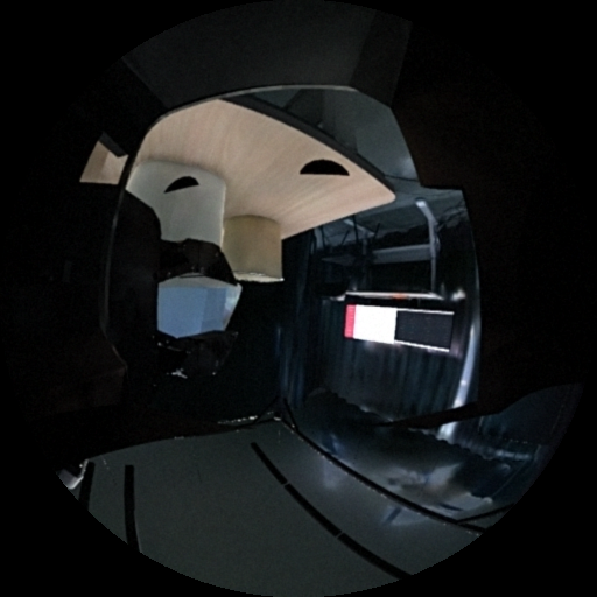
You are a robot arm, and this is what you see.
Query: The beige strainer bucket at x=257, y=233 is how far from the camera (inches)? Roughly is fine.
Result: 16 in
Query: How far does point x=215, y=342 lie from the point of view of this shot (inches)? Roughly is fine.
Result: 6 in
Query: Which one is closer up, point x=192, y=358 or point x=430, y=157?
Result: point x=430, y=157
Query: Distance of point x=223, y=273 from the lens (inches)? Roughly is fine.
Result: 7 in
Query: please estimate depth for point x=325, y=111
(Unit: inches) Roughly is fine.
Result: 8 in
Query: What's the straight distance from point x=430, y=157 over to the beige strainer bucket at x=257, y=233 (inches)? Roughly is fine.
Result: 16 in
